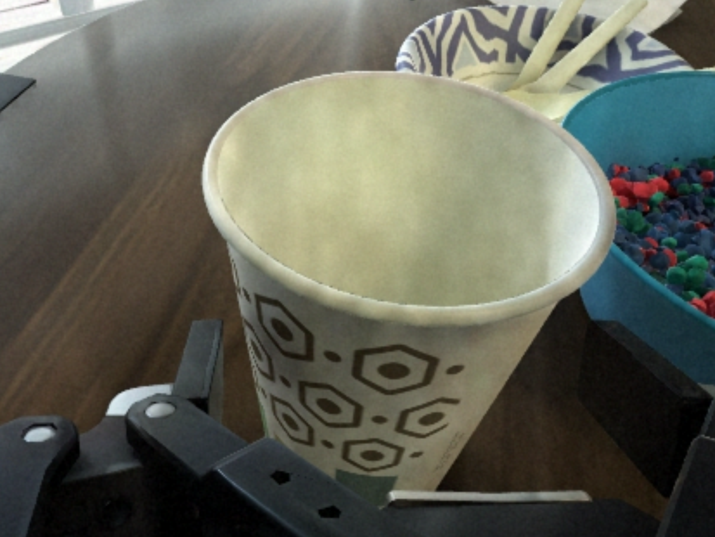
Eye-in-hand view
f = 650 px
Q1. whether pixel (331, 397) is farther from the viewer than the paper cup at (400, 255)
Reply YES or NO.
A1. NO.

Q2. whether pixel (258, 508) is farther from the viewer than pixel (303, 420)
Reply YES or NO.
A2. NO.

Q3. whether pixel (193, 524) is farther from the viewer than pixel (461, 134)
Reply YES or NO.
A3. NO.

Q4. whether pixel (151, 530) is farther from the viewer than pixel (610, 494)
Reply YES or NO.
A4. NO.

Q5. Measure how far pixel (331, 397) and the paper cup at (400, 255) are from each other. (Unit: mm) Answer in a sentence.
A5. I'd say 76 mm.

